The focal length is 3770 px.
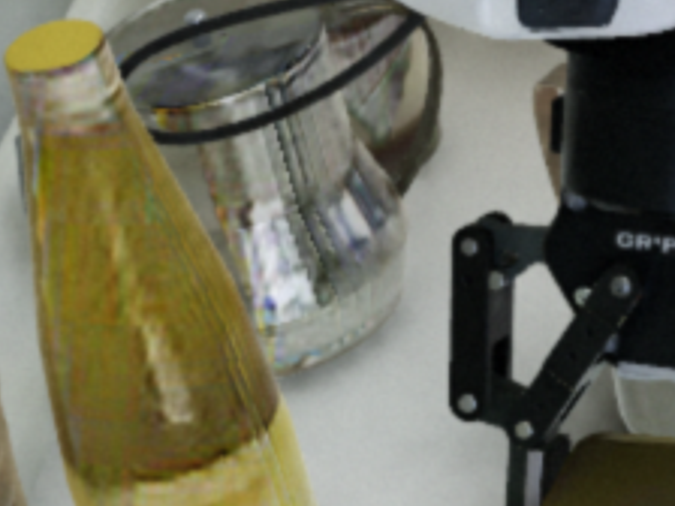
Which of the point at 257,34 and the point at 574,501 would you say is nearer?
the point at 574,501

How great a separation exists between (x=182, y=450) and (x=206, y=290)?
0.05 m

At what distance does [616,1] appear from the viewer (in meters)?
1.05

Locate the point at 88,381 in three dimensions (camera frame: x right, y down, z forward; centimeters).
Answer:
(-7.7, 3.9, 116.0)

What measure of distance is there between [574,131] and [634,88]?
0.096 ft

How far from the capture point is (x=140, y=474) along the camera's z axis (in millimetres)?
1172

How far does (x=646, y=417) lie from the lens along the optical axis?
1.35 m

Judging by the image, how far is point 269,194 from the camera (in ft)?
4.64

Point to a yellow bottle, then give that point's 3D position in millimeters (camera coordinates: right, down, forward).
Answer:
[203,474], at (-42, 69, 1173)

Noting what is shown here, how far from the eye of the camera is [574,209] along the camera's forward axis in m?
1.12

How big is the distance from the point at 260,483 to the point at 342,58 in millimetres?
358

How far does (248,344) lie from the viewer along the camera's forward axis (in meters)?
1.18

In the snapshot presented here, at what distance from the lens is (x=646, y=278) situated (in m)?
1.11

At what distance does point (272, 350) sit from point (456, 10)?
40.7cm

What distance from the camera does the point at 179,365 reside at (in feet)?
3.79

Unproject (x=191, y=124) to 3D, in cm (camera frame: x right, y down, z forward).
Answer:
(-5.4, -4.7, 139.4)
